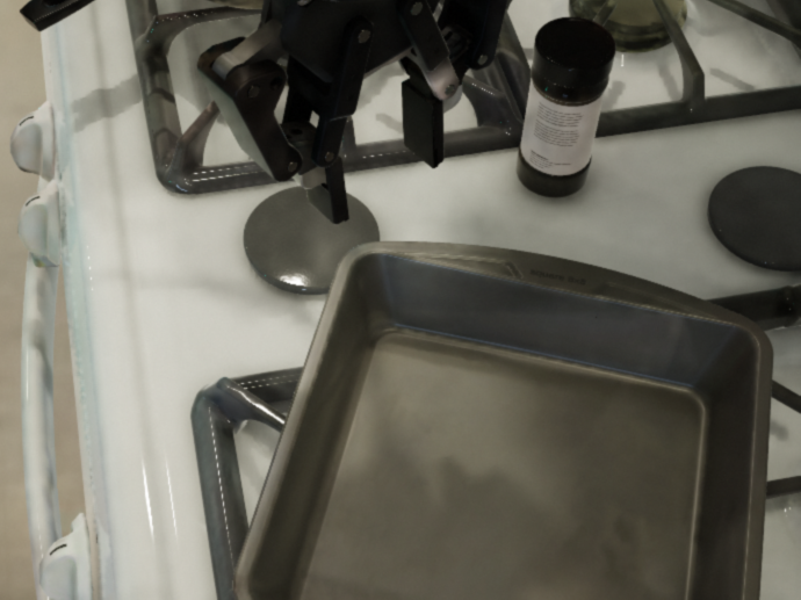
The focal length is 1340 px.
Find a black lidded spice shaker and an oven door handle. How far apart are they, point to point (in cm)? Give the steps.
Black lidded spice shaker: at (564, 153), depth ≈ 78.6 cm
Oven door handle: at (33, 382), depth ≈ 90.3 cm
Gap in the image plane ≈ 36.9 cm
Depth gap = 90.3 − 78.6 = 11.7 cm
Total distance = √(gap in the image plane² + depth gap²) = √(36.9² + 11.7²) = 38.7 cm
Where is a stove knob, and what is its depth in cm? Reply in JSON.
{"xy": [40, 127], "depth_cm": 91.8}
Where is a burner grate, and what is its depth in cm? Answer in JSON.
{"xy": [142, 12], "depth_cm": 90.5}
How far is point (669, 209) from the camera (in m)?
0.81
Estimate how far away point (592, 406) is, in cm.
68.3
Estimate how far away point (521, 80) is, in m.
0.87
